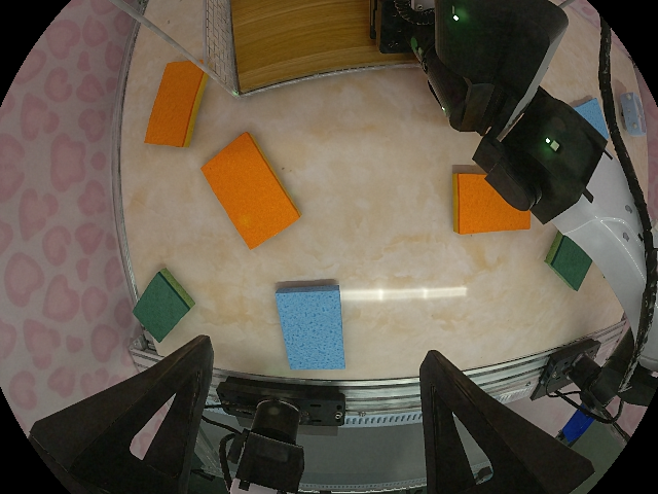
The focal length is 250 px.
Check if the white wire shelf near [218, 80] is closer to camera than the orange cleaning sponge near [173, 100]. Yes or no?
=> Yes.
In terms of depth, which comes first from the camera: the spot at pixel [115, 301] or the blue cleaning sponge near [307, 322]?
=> The blue cleaning sponge near [307, 322].
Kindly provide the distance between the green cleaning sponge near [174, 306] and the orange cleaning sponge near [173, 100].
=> 26.7 cm.
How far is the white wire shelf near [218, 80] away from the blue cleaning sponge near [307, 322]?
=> 27.9 cm.
